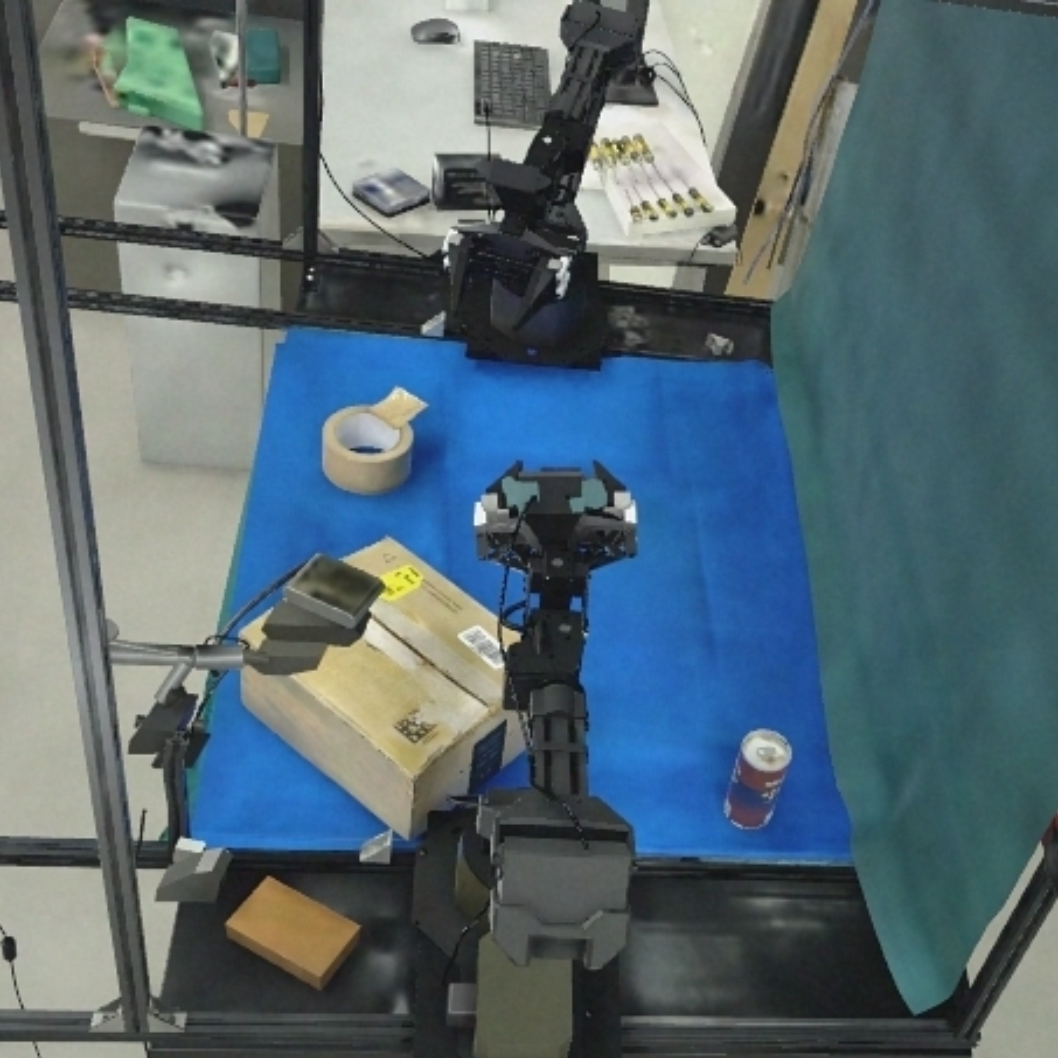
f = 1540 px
gripper opening for the brown block @ <286, 940> (m)	0.07
real length of the brown block @ <286, 940> (m)	0.11
viewer distance to the keyboard @ <507, 94> (m)	2.65
camera-nearest of the brown block @ <286, 940> and the case @ <398, 195>	brown block
